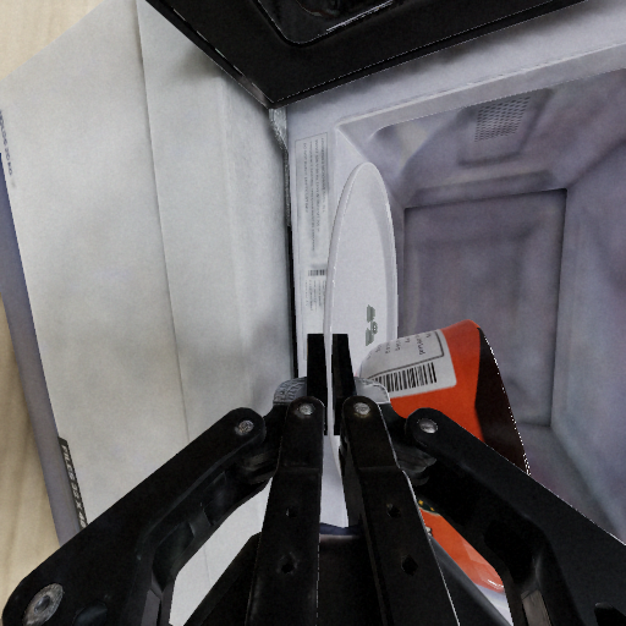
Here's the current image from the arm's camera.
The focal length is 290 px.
For this image, determine the depth of the point at 463,53. I need it in mm.
140 mm.
Please report the distance between the lens and the point at 335,158. I need it in mm.
175 mm.
In this picture, how far from the camera is the point at 40,316? I need it in mm.
266 mm.
what depth is the point at 363,131 at
I need it in mm.
183 mm.
Distance, the point at 363,131 to the point at 514,59? I need it in mm.
79 mm.
How far is the point at 309,388 from me, looking through this camera? I need it in mm.
100 mm.
Distance from the point at 309,388 to the point at 463,53? I need it in mm.
175 mm.
what is distance of the point at 245,307 to the camera
I need it in mm.
168 mm.
